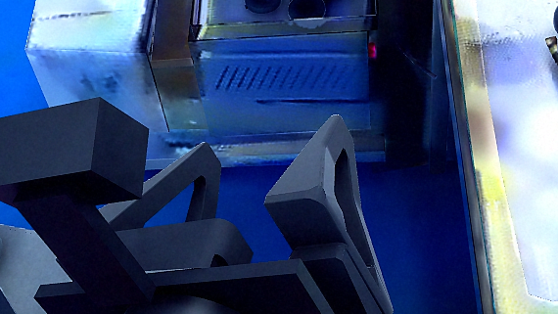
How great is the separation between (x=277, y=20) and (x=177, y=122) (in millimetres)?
274

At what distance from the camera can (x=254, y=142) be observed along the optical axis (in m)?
1.529

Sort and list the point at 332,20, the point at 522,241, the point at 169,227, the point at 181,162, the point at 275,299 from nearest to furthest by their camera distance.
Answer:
1. the point at 275,299
2. the point at 169,227
3. the point at 181,162
4. the point at 522,241
5. the point at 332,20

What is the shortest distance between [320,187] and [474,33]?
438 mm

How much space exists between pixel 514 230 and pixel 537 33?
0.162 meters

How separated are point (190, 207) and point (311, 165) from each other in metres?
0.089

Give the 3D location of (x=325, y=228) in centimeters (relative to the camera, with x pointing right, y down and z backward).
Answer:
(1.5, 2.3, -34.6)

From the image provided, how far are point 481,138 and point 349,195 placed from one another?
0.320 m

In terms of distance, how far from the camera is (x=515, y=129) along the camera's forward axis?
69.8 cm

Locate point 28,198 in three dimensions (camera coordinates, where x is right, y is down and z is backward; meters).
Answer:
(-0.071, 0.012, -0.302)

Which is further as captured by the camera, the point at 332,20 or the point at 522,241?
the point at 332,20

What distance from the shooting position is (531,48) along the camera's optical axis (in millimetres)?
737

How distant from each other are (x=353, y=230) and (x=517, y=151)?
12.81 inches

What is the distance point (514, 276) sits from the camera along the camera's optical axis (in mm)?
636

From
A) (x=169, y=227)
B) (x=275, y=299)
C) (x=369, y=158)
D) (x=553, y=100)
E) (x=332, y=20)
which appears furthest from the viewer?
(x=369, y=158)

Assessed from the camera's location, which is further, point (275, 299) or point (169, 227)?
point (169, 227)

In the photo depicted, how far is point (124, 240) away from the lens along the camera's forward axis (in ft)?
1.214

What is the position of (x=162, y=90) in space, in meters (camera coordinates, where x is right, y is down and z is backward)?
(-0.163, -0.093, -1.484)

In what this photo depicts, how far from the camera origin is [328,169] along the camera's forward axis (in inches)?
14.41

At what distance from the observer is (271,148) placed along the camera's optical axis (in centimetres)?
152.0

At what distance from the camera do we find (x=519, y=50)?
73.7cm

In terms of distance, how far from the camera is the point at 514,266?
64.0 centimetres

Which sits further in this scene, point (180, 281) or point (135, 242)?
point (135, 242)
